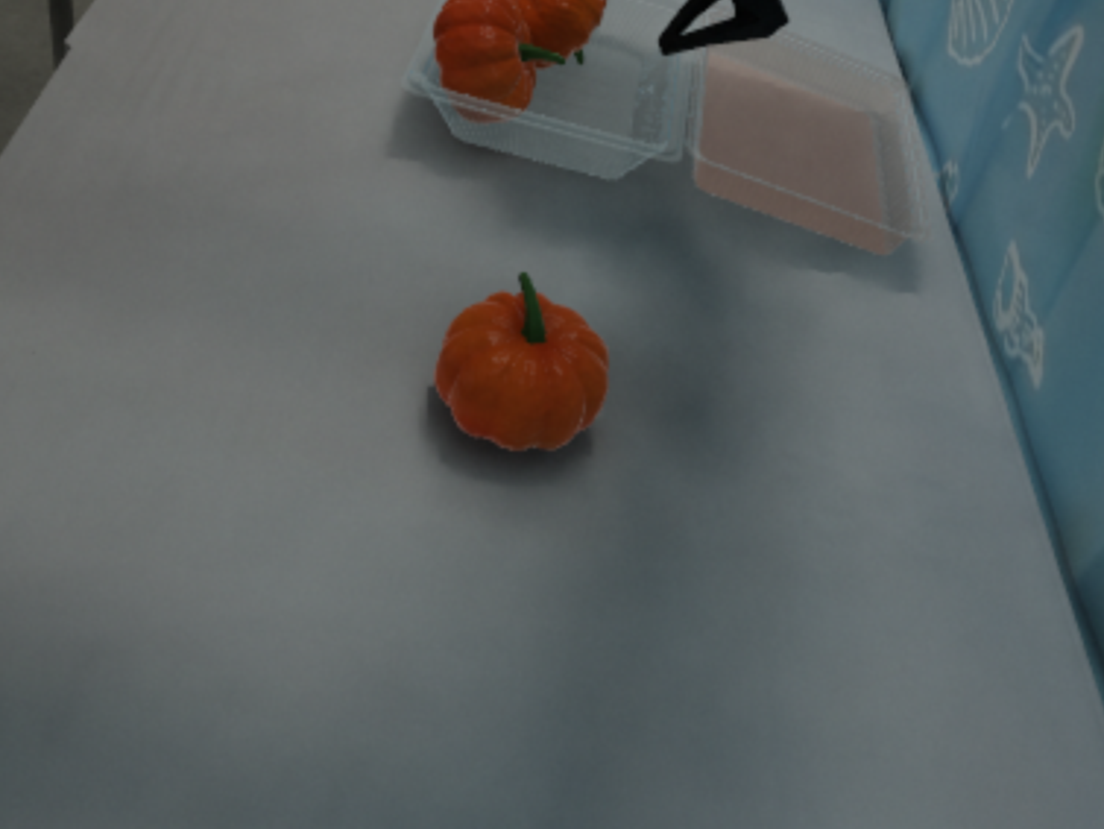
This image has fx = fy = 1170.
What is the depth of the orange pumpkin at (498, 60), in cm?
75.1
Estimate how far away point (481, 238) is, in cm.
72.1
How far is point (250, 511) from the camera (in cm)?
53.6
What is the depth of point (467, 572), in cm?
54.6
